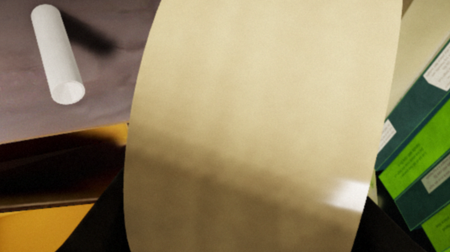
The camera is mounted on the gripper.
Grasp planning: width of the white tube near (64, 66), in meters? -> 0.027 meters
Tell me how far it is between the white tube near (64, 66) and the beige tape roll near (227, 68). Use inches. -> 12.2 inches
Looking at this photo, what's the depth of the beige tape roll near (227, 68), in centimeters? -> 7.8 centimeters
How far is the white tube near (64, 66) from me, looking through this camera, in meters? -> 0.356 meters
